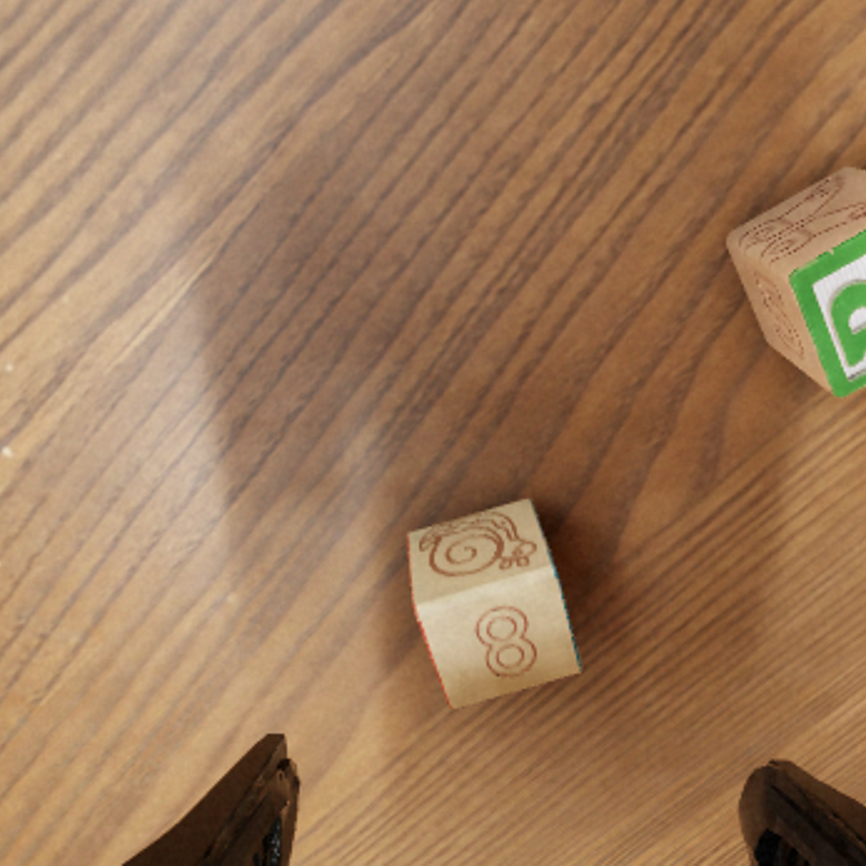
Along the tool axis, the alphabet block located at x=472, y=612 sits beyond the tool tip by 36 millimeters.
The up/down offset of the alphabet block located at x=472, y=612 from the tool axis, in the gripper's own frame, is 9 millimeters up.
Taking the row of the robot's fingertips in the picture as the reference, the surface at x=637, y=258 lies above it.
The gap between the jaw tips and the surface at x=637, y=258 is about 104 millimeters.
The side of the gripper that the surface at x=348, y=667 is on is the left.
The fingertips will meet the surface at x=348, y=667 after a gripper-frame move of 41 millimeters left, 26 millimeters down and 67 millimeters forward.
